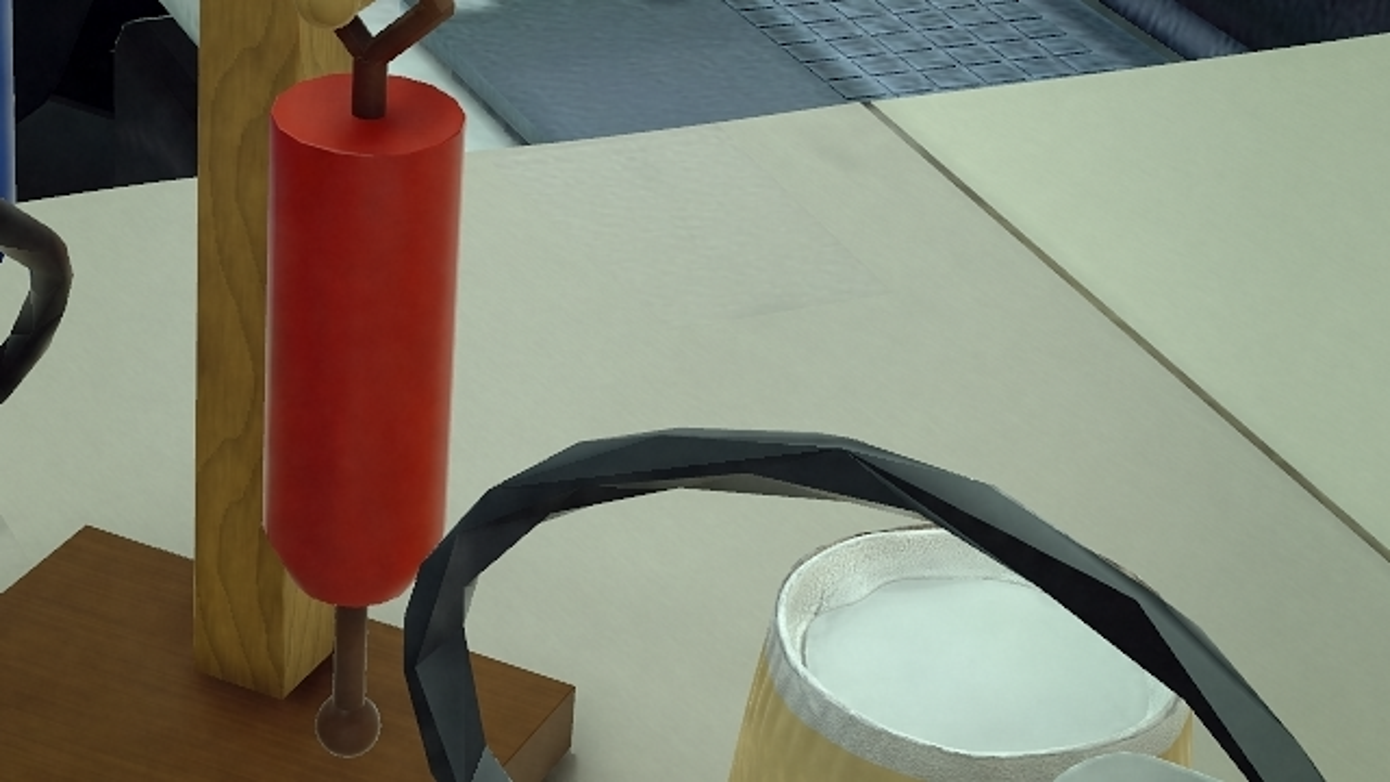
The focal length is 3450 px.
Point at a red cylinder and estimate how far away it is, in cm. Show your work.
Location: (326, 281)
Edge pixels: (265, 376), (453, 380)
Size in pixels = sqrt((453 - 265)^2 + (380 - 376)^2) = 188 px
Real size: about 2.4 cm
Depth = focal length * real size / size in pixels = 3450 * 2.4 / 188 = 44.0 cm
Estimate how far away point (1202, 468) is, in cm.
63.6
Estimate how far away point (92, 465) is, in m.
0.61
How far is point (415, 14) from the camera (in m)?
0.42
